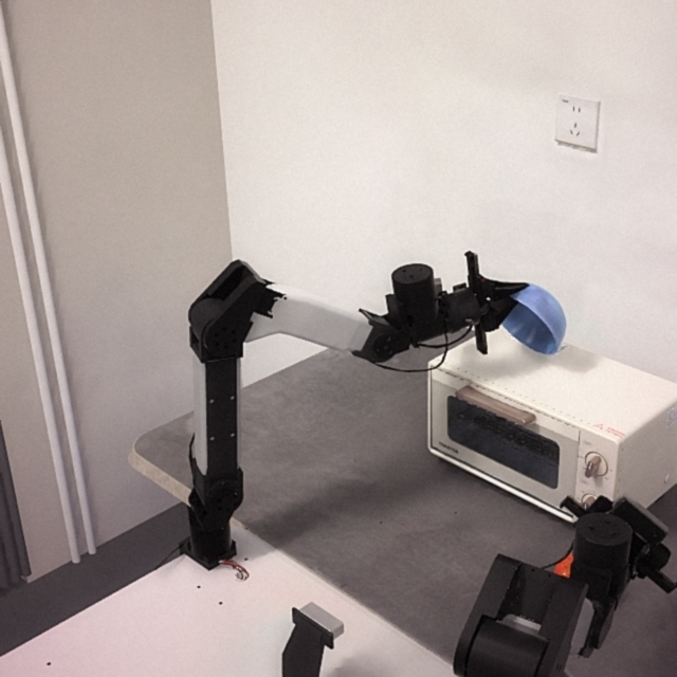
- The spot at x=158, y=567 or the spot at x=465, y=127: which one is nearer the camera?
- The spot at x=158, y=567.
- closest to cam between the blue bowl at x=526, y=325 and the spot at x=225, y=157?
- The blue bowl at x=526, y=325.
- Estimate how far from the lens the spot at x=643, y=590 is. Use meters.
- 1.47 m.
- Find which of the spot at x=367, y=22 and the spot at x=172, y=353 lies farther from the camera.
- The spot at x=172, y=353.
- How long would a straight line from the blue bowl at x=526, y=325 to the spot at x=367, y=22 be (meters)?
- 0.83 m.
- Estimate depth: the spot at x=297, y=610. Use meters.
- 1.27 m.
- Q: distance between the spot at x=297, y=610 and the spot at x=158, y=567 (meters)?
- 0.32 m.
